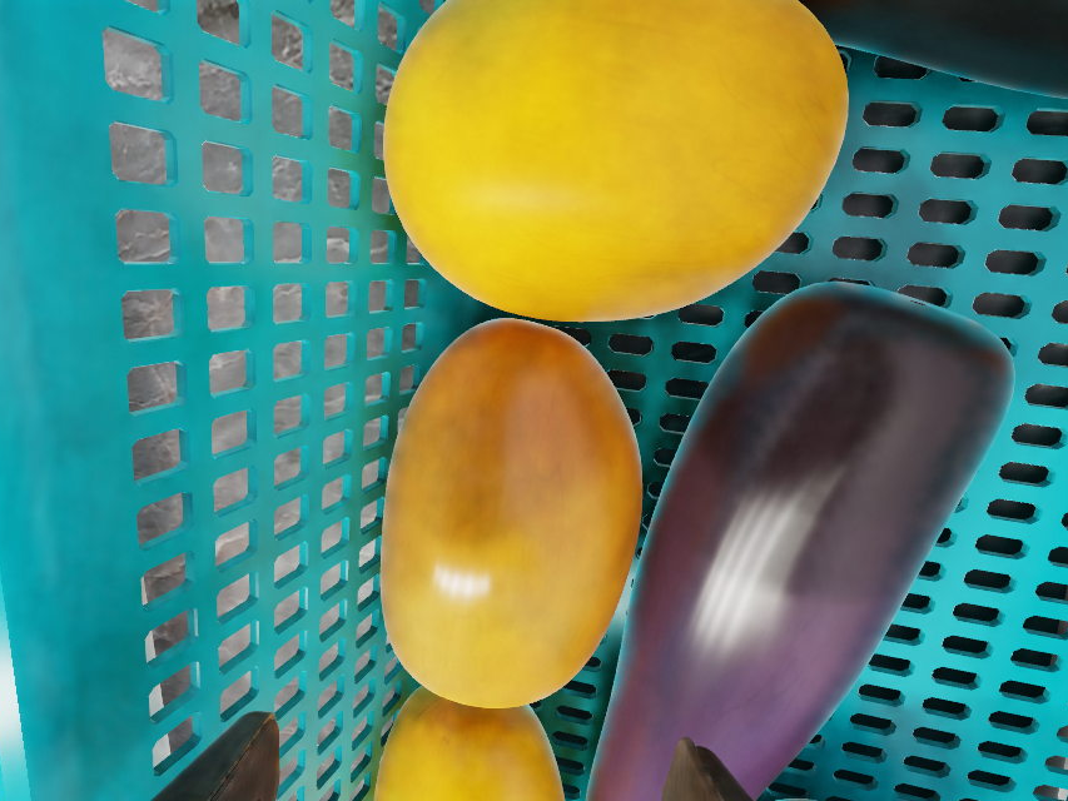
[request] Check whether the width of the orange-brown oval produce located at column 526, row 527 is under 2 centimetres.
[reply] no
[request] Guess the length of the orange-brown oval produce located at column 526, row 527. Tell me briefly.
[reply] Along its longest axis, the orange-brown oval produce located at column 526, row 527 measures 8.4 centimetres.
